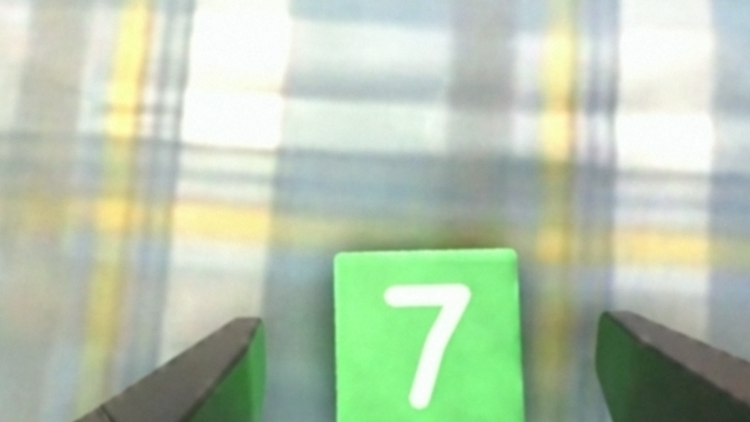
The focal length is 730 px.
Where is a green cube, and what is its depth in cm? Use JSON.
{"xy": [441, 328], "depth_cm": 11.8}
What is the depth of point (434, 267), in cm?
11.9
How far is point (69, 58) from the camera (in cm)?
15.3
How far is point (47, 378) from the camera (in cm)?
14.5
